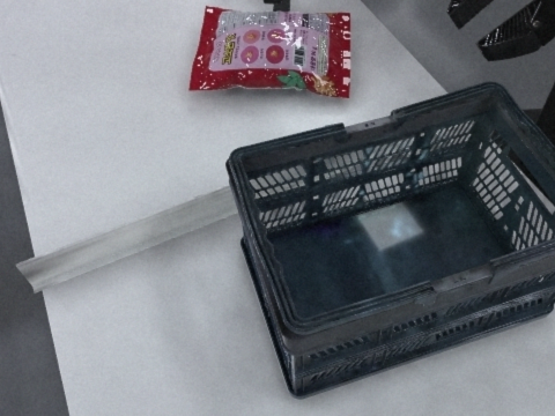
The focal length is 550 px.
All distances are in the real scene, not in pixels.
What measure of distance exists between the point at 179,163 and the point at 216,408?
0.33 m

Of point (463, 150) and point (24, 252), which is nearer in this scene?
point (463, 150)

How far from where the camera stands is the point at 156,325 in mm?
598

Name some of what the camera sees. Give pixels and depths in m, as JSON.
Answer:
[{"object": "white strip", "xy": [90, 259], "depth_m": 0.640}, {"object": "red snack bag", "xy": [281, 50], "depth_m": 0.776}, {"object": "dark blue crate", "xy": [415, 299], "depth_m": 0.424}]

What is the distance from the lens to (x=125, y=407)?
54.7cm

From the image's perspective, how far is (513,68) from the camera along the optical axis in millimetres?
1971

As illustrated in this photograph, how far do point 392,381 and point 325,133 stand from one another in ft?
0.85

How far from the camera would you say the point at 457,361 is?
560mm

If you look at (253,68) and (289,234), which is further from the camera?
(253,68)

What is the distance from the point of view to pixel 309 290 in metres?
0.61

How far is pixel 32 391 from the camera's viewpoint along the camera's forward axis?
1329mm

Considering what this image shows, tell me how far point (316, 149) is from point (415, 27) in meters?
1.79

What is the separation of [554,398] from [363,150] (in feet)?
1.03

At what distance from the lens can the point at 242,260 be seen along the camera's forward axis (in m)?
0.64

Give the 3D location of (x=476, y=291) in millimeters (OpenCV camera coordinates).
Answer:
(171, 72, 461)

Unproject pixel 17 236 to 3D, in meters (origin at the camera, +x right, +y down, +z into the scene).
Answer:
(-0.743, 0.081, 1.603)

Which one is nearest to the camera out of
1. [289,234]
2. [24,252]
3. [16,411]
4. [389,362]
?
[389,362]

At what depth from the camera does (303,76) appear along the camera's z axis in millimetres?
776
